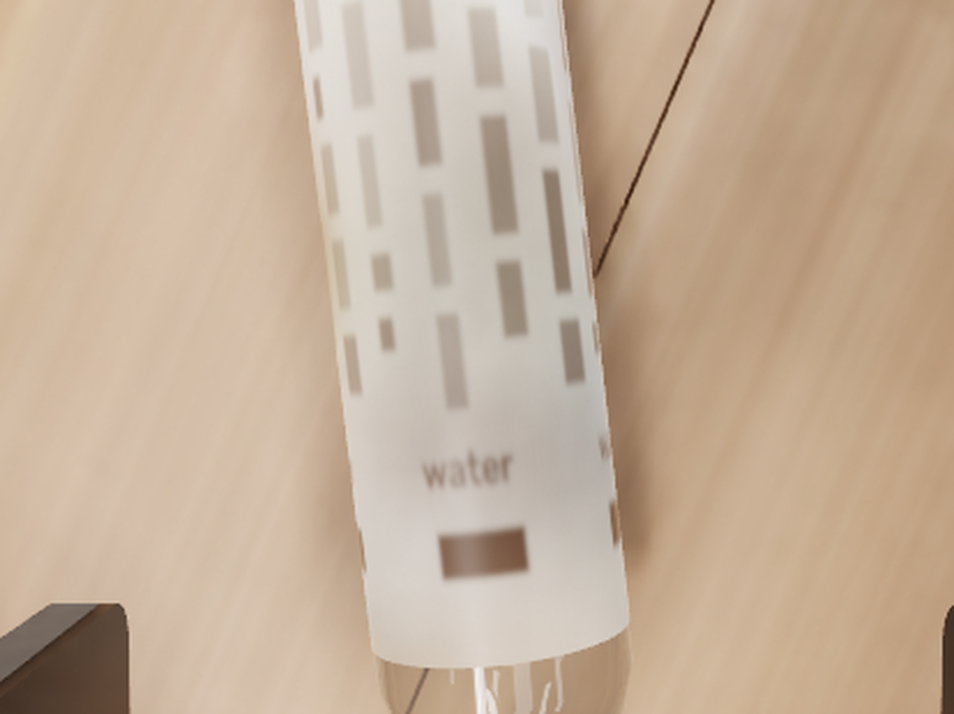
If you want to line up with the spot at (865, 530), is it a left or a right move?
Should be right.
Gripper-frame vertical error to the spot at (927, 247)?
Offset is 0.054 metres up.
Compute the lateral displacement of the spot at (927, 247) from the center of the fingertips.
0.088 metres right.
How far ahead of the fingertips is the white patterned container at (489, 553), measured along the gripper's pointing direction?
Around 0.070 metres to go.
What left-right shift would put the TCP in line with the white patterned container at (489, 553)?
About 0.004 metres left, I think.
how far ahead along the gripper direction is the spot at (865, 530)
0.120 metres in the pointing direction.
